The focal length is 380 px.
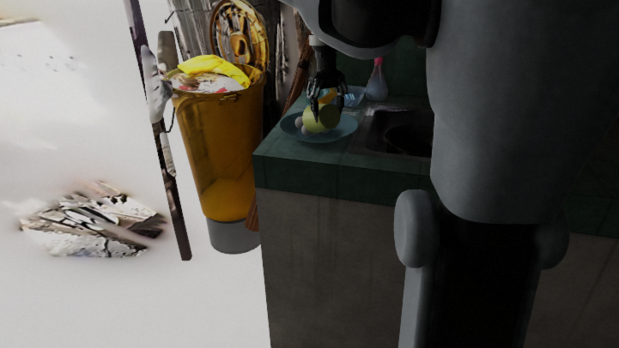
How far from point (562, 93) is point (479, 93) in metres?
0.089

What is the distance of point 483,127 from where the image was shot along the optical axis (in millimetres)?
477

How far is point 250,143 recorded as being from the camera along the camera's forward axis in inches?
66.45

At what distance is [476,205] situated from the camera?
54.4 centimetres

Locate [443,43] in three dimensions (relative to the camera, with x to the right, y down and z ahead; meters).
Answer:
(0.168, -0.164, 0.472)

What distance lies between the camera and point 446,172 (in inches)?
22.60

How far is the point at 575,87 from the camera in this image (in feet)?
1.410

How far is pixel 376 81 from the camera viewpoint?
4.506 ft

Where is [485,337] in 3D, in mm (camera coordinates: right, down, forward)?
(321, 299, 686)

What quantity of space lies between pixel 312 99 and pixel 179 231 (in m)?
1.188

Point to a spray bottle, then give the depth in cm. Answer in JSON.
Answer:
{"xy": [375, 89], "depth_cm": 137.8}

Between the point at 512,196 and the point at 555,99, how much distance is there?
0.484ft

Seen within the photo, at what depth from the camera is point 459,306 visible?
26.19 inches

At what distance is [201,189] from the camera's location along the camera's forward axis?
180.4cm

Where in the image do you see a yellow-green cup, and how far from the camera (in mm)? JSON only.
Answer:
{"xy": [331, 117], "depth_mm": 997}

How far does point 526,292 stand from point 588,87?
39.6 cm

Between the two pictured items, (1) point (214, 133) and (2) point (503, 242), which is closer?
(2) point (503, 242)

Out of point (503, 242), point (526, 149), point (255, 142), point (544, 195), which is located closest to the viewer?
point (526, 149)

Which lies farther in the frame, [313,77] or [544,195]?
[313,77]
